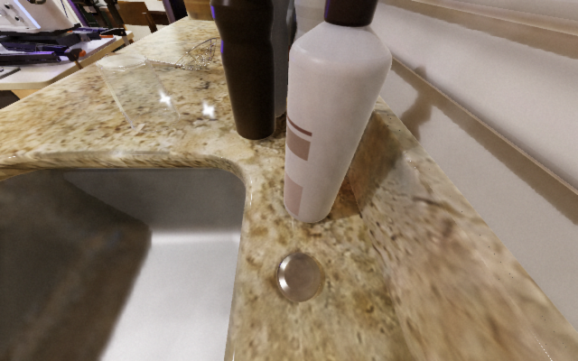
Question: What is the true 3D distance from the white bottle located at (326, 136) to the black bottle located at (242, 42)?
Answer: The distance separating the white bottle located at (326, 136) and the black bottle located at (242, 42) is roughly 0.174 m.

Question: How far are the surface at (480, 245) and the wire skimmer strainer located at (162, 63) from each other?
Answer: Between the surface at (480, 245) and the wire skimmer strainer located at (162, 63), the distance is 0.706 m.

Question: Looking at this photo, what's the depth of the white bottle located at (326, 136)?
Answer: The white bottle located at (326, 136) is at a depth of 0.116 m.

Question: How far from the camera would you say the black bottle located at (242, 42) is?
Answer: The distance between the lens and the black bottle located at (242, 42) is 0.204 m.

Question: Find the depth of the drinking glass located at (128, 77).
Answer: From the lens, the drinking glass located at (128, 77) is about 0.254 m away.

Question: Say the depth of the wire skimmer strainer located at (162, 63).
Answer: The wire skimmer strainer located at (162, 63) has a depth from the camera of 0.497 m.

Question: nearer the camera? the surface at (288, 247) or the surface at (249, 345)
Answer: Out of the surface at (288, 247) and the surface at (249, 345), closest to the camera is the surface at (249, 345).

